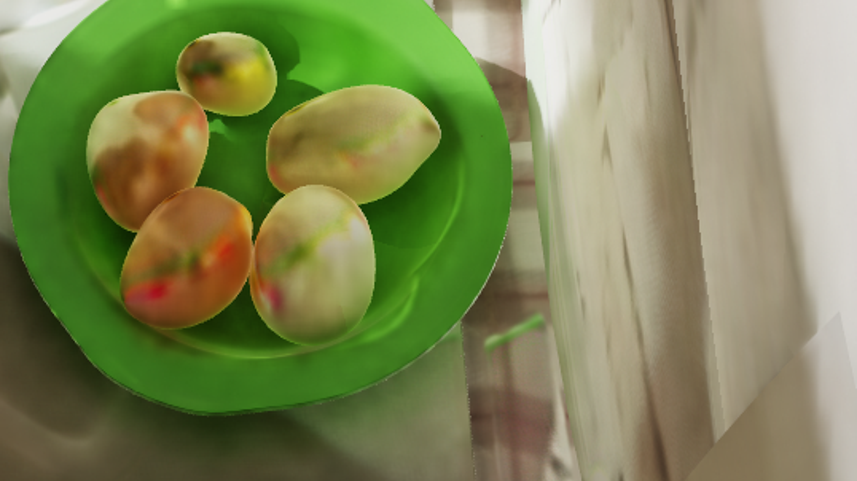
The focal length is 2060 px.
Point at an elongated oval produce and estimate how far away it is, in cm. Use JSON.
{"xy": [376, 129], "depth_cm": 84.0}
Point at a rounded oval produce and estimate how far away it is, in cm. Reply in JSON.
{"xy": [134, 166], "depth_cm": 83.5}
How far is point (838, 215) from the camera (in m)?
0.37
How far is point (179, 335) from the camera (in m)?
0.84
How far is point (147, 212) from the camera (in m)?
0.84
